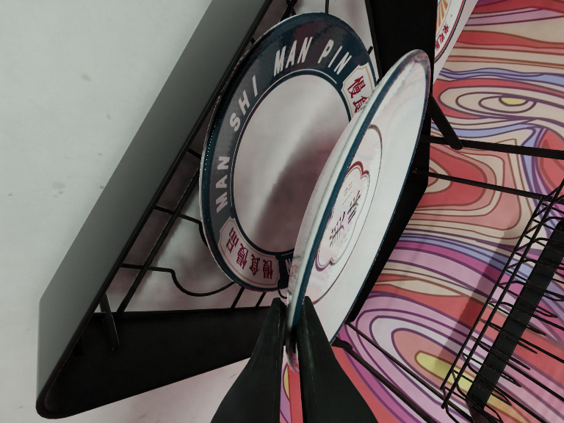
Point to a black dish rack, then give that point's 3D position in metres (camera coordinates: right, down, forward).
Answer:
(121, 355), at (-0.077, 0.069, 0.105)

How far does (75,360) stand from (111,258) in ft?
0.20

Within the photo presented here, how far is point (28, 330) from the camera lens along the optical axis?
11.6 cm

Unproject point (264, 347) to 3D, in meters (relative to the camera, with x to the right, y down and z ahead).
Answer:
(-0.006, 0.042, 0.067)

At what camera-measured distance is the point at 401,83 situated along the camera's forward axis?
0.11 m

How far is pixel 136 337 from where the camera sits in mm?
118

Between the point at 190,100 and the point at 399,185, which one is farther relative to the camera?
the point at 399,185

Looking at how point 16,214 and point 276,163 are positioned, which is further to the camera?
point 276,163

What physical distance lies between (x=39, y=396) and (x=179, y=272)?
10.4 cm

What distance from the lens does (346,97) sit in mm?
183

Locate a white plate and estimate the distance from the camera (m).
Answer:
(319, 260), 0.140 m

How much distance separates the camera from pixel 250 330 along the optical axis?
184 mm

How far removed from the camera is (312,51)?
0.436 feet

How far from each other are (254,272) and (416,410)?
0.636 feet

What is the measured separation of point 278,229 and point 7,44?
0.16m

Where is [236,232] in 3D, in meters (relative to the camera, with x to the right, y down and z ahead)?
(-0.030, 0.014, 0.144)

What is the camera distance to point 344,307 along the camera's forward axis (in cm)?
19.7

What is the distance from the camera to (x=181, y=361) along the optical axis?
0.12m

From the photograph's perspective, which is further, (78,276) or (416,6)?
(416,6)
